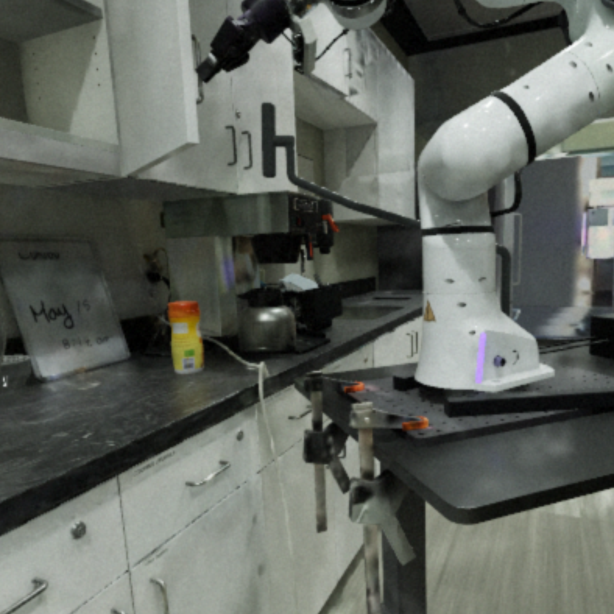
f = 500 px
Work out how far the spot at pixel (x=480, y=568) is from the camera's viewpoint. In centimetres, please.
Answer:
about 166 centimetres
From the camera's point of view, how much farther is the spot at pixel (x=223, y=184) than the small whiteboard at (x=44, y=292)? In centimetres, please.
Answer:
about 19 centimetres
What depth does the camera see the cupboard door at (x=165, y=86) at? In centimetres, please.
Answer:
about 91 centimetres
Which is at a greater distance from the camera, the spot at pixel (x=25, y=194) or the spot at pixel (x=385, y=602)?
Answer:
the spot at pixel (x=25, y=194)
